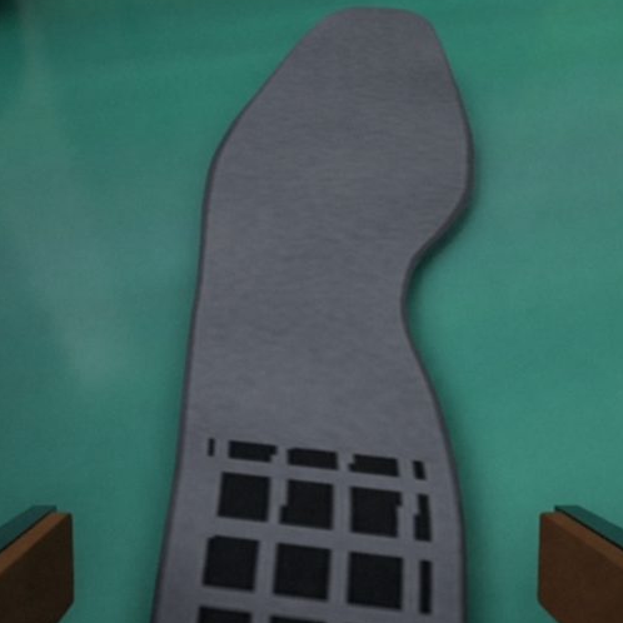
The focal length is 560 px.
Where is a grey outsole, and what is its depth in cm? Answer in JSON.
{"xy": [344, 601], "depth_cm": 10.3}
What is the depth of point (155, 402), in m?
0.143
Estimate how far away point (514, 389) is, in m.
0.145
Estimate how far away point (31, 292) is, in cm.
16.5
